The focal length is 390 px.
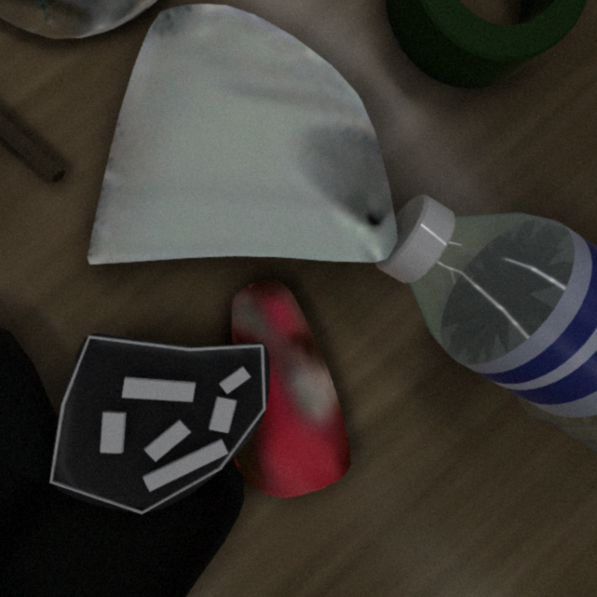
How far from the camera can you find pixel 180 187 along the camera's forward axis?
0.392ft

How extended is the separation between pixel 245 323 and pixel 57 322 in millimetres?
66

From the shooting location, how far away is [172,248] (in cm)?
12.0

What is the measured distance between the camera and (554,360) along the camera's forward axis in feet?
0.350

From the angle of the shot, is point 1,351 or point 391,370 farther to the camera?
point 391,370

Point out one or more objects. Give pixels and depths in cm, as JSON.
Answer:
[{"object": "green tape roll", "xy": [456, 38], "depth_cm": 12.6}, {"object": "red sachet", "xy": [314, 431], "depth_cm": 14.3}, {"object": "thin dark rod", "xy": [12, 134], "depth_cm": 12.5}, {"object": "white wedge", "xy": [264, 136], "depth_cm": 11.7}]

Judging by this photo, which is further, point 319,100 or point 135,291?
point 135,291

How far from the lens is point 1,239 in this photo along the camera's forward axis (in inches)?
5.23

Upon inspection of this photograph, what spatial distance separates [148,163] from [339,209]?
60mm

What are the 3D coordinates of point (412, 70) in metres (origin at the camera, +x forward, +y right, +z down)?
(0.147, 0.043, -0.086)

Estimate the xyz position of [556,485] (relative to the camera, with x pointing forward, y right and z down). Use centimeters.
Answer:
(17.1, 10.9, 7.9)

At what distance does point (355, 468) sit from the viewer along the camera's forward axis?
0.157 metres

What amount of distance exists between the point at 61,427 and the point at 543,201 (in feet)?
0.623

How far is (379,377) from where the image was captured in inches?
6.12

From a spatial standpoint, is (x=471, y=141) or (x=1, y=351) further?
(x=471, y=141)

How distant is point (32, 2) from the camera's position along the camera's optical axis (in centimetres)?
12.3

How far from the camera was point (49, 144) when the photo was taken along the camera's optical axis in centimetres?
13.2

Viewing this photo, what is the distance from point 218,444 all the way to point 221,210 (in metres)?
0.074
